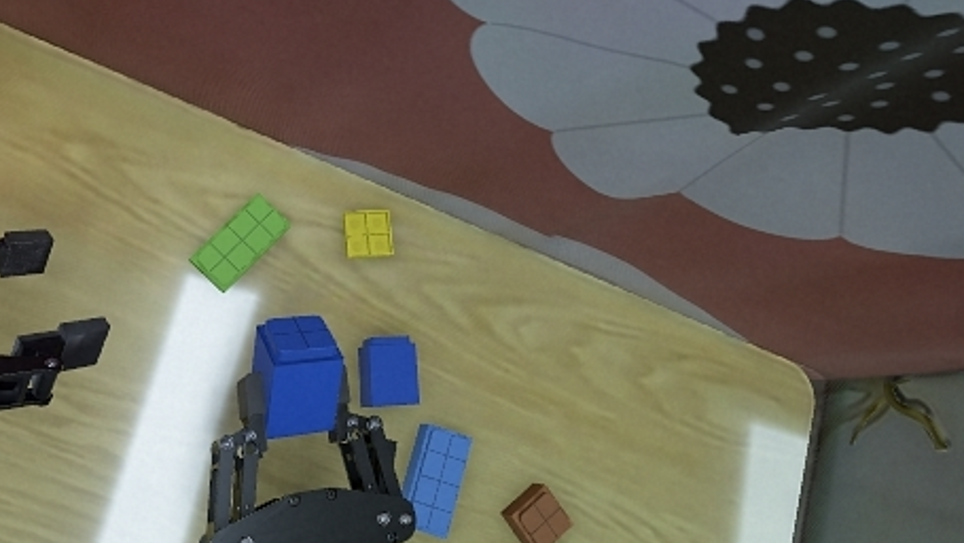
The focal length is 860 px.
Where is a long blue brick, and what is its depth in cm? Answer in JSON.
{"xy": [445, 457], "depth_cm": 54.8}
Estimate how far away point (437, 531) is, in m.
0.54
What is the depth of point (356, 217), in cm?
59.3
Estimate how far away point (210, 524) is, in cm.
35.5
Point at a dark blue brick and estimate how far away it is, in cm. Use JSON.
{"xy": [304, 408], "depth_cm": 37.5}
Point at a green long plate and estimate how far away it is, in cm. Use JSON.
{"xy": [219, 266], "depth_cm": 55.5}
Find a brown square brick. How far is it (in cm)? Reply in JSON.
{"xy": [532, 518], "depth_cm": 55.3}
